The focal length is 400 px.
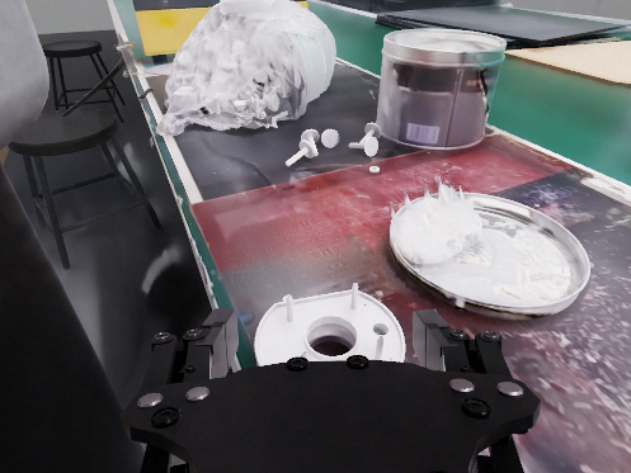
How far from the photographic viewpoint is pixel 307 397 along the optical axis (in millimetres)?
90

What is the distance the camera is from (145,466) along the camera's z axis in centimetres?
9.5

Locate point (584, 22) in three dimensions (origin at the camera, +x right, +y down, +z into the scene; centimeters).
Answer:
(71.1, -56.7, 104.3)

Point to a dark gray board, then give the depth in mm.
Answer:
[505, 18], 1098 mm

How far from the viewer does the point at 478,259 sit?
0.283 m

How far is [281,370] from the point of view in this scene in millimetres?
102

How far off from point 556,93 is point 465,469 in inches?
29.19

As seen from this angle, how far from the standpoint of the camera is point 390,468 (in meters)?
0.068

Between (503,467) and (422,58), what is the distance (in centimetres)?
37.9

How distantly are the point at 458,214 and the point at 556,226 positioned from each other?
7.3 cm

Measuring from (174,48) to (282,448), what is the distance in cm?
81.3

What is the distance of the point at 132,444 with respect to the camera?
31.9 centimetres

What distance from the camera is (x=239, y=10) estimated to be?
0.521 meters

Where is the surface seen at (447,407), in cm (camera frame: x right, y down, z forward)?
(2.8, 3.6, 8.4)

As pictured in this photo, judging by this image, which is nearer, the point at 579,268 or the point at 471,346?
the point at 471,346

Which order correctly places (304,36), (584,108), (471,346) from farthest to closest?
(584,108)
(304,36)
(471,346)

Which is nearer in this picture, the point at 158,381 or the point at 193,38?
the point at 158,381

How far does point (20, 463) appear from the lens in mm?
213
